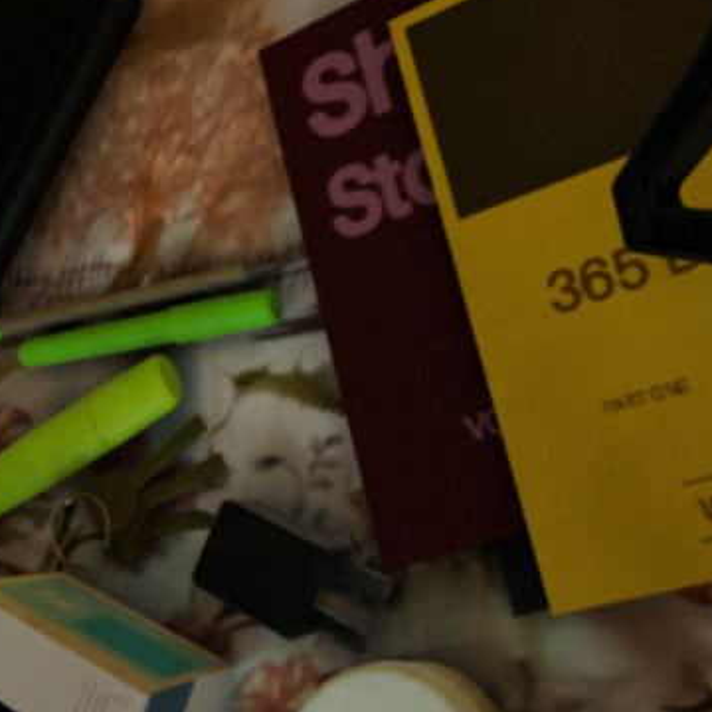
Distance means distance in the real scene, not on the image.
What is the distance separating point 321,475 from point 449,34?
0.506ft

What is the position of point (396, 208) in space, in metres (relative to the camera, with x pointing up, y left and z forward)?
(0.048, -0.013, 0.273)

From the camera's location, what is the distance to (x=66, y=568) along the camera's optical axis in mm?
350

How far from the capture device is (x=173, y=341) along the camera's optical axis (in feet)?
1.091

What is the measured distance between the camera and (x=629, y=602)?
0.888 feet

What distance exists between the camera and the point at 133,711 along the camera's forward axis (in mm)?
267

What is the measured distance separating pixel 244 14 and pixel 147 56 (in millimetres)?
47

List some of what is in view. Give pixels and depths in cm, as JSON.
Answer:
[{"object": "yellow highlighter", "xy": [76, 445], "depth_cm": 33.3}, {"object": "green pen", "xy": [62, 345], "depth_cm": 34.7}]

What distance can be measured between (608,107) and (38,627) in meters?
0.233

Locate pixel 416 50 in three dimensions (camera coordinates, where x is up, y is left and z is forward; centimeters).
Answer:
(9.8, -1.9, 26.8)

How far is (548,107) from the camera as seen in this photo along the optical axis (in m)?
0.246

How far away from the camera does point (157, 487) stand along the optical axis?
0.329 m

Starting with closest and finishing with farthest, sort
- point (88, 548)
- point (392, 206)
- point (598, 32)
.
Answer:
point (598, 32)
point (392, 206)
point (88, 548)

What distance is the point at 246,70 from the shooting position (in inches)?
13.58

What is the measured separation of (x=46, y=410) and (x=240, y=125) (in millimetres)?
139

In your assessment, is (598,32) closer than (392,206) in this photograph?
Yes

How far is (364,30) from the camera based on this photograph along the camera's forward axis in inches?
11.25

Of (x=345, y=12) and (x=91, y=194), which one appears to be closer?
(x=345, y=12)
